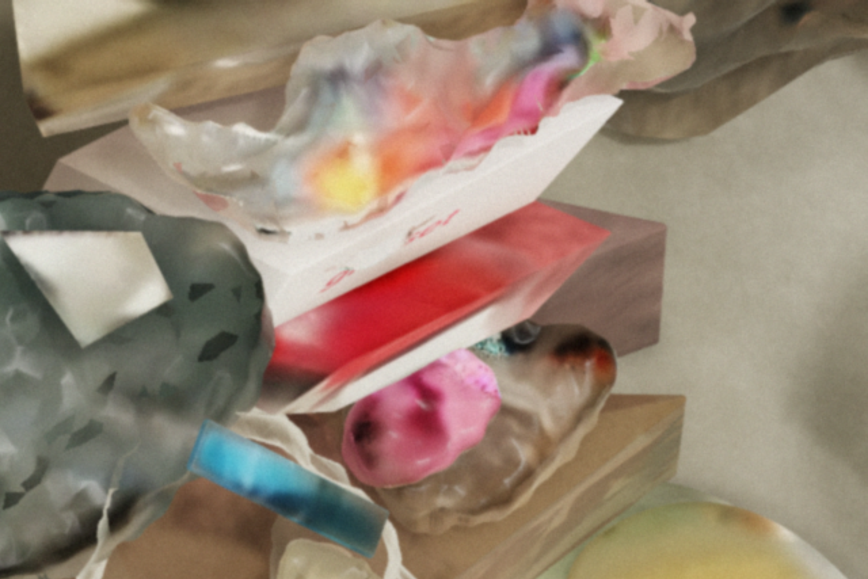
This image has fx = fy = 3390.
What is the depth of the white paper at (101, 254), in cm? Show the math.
Actual size: about 4.4 cm
Edge pixels: (40, 289), (141, 233)
Apparent size = sqrt((141 - 40)^2 + (289 - 233)^2) = 115 px
Distance from the camera = focal length * actual size / apparent size = 3390 * 4.4 / 115 = 129.7 cm
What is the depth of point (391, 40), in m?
1.297
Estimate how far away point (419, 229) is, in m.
1.359
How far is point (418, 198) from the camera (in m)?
1.333
